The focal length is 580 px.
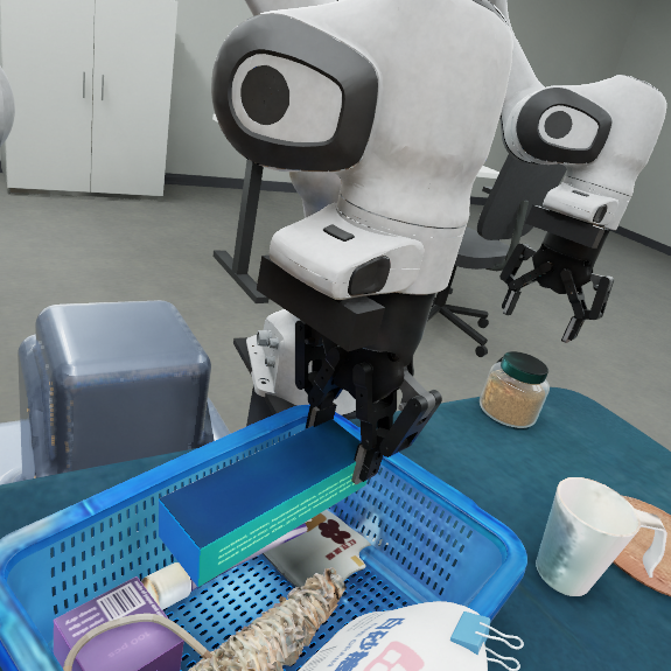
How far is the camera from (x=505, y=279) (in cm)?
84.6

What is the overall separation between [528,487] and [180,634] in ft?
1.59

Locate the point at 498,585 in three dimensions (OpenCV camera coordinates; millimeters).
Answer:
(128, 196, 460)

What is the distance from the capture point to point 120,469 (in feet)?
2.08

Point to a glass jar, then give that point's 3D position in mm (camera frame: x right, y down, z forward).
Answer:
[508, 400], at (252, 95, 852)

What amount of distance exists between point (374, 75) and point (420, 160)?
0.05m

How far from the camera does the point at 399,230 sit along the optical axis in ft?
1.17

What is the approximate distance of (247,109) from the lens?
1.135 ft

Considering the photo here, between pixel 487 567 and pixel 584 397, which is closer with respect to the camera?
pixel 487 567

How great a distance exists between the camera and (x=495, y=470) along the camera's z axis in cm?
76.7

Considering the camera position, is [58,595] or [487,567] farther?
[487,567]

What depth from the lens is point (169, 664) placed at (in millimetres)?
428

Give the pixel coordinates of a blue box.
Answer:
(228,504)

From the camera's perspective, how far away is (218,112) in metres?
0.36

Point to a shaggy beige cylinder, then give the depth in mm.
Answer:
(286, 629), 456 mm

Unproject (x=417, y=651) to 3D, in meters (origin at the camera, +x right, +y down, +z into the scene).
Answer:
(0.052, 0.203, 0.377)

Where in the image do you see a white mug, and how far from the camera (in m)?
(589, 512), 0.625 m

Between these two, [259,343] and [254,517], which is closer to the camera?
[254,517]

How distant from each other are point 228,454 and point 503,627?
306mm

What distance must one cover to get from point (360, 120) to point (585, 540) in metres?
0.45

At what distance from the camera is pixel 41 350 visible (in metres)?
0.81
